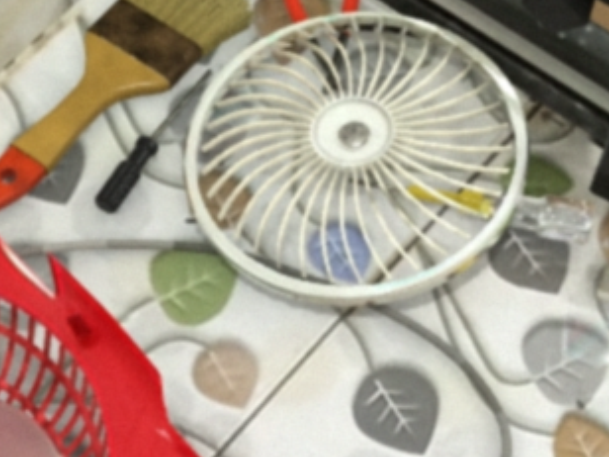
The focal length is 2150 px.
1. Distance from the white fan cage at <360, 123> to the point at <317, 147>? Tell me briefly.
Around 0.028 meters, point to point.
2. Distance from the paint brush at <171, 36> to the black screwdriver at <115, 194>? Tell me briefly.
Around 0.112 meters, point to point.
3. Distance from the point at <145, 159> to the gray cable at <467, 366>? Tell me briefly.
Around 0.219 meters, point to point.
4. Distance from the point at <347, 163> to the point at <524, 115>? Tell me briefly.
Around 0.106 meters, point to point.
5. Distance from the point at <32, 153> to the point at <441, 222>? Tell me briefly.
Around 0.232 meters, point to point.
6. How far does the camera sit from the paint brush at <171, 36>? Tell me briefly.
Estimated at 1.249 meters.
